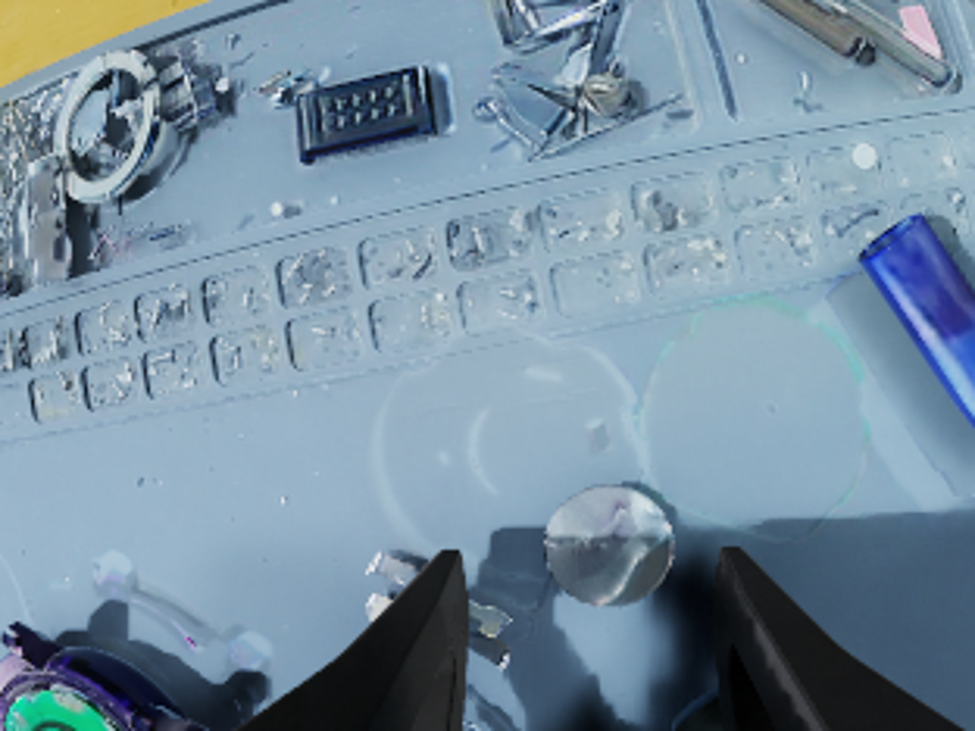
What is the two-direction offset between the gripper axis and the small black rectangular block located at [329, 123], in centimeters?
Shift 4.2 cm to the left and 6.2 cm up.
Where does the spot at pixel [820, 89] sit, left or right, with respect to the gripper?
Right.
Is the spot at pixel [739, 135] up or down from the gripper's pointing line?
For pointing at the spot at pixel [739, 135], the required vertical shift in the gripper frame is up.
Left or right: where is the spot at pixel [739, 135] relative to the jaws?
Should be right.
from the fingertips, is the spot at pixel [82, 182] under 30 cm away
Yes.
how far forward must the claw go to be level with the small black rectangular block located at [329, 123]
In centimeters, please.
About 3.6 cm.
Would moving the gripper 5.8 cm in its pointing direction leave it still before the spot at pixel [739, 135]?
No.
